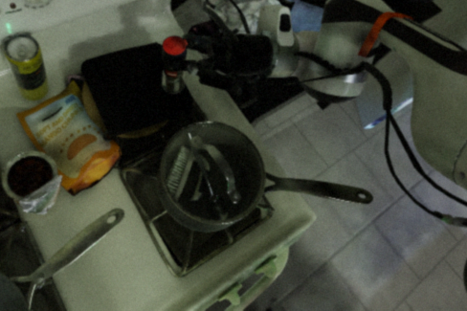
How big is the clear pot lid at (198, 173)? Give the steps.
Real size: about 16.9 cm
Endpoints: (161, 173), (266, 173)
Apparent size = 266 - 161 = 105 px
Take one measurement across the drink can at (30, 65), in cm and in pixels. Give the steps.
Real size: about 5.7 cm
Endpoints: (11, 72), (43, 61)
Apparent size = sqrt((43 - 11)^2 + (72 - 61)^2) = 34 px
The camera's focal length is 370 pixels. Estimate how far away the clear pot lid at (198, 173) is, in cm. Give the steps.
Distance from the camera = focal length * real size / apparent size = 370 * 16.9 / 105 = 59.6 cm
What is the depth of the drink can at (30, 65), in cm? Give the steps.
Distance from the camera = focal length * real size / apparent size = 370 * 5.7 / 34 = 62.0 cm
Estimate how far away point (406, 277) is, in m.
1.625
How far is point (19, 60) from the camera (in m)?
0.594
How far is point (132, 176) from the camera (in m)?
0.697
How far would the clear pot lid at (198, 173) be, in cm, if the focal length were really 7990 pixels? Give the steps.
Distance from the camera = focal length * real size / apparent size = 7990 * 16.9 / 105 = 1286.0 cm
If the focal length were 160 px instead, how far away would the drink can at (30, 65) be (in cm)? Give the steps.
Distance from the camera = focal length * real size / apparent size = 160 * 5.7 / 34 = 26.8 cm
